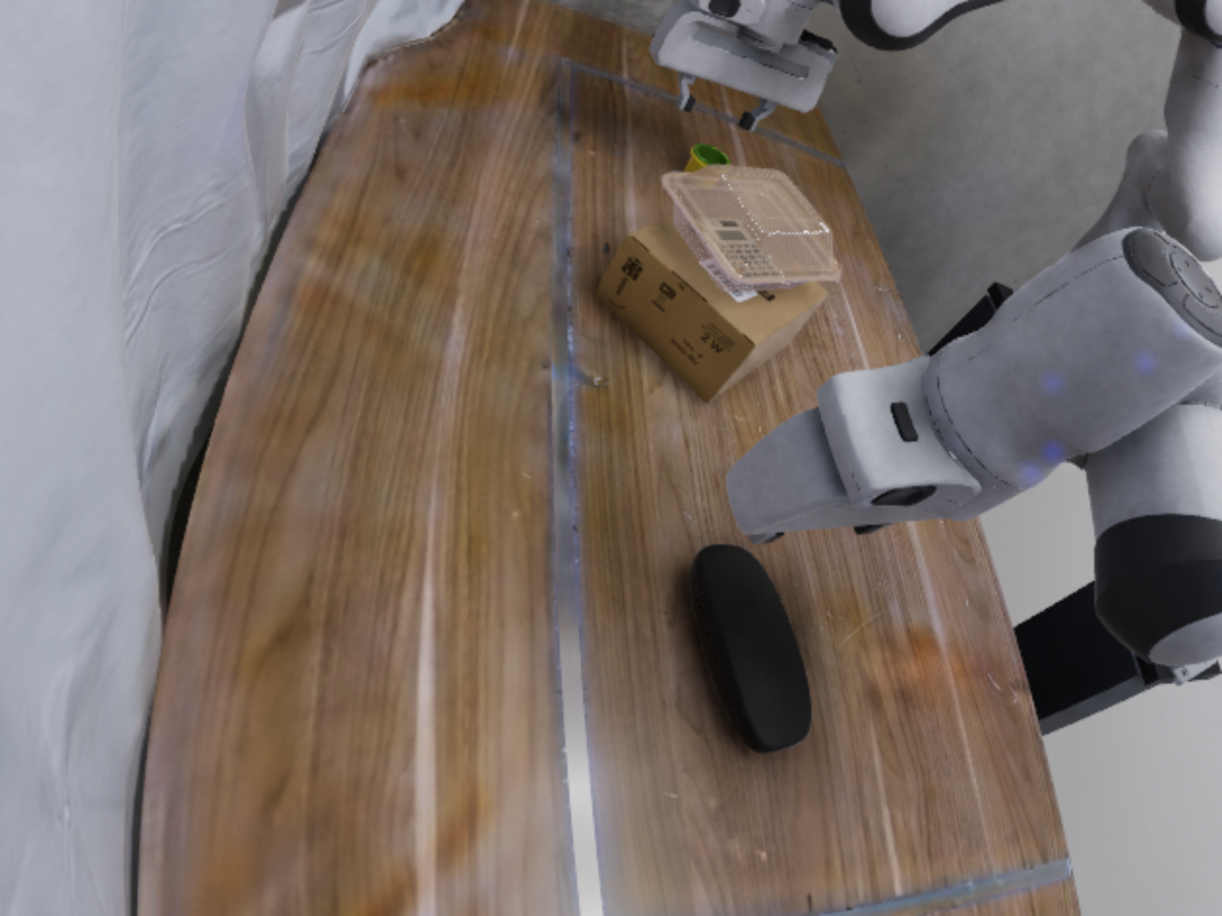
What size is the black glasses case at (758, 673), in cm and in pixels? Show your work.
Actual size ≈ 16.0 cm
Edges: (715, 544), (784, 749)
Size in the image = √((784 - 715)² + (749 - 544)²) = 216 px
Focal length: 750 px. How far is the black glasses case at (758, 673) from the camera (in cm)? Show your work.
Distance = focal length · actual size / size in the image = 750 · 16.0 / 216 = 55.6 cm
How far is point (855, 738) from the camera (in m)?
0.562
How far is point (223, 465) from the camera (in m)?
0.437
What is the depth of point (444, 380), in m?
0.561
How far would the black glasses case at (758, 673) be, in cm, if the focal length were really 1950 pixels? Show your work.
Distance = focal length · actual size / size in the image = 1950 · 16.0 / 216 = 144.4 cm
